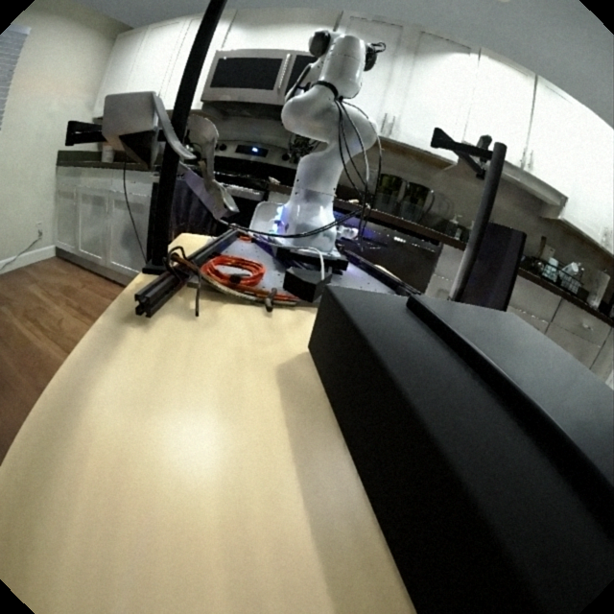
> Is point (462,444) more distant from the camera than 0.07 metres?
yep
> How far off is the cabinet door at pixel (424,89) from whoever took this picture?
Seen from the camera, the cabinet door at pixel (424,89) lies at a depth of 1.2 metres.
> The dish rack at pixel (569,280) or the black box at pixel (578,400): which one is farther away from the camera?
From the camera's viewpoint, the farther of the dish rack at pixel (569,280) and the black box at pixel (578,400) is the dish rack.
> Distance of point (139,87) from the lens?
From the lens, point (139,87) is about 1.5 metres away.
> Range to point (198,20)?
The camera sees point (198,20) at a depth of 1.3 metres.
> the camera and the cord at pixel (238,295) more than 1 metre apart?
nope
> From where the camera sits, does point (513,95) lie nearer than point (83,198)?
yep
> Find the real distance, not the image one, between the dish rack at pixel (569,280) and the cord at pixel (238,295).
From the dish rack at pixel (569,280) to the cord at pixel (238,295) it is 2.1 metres.
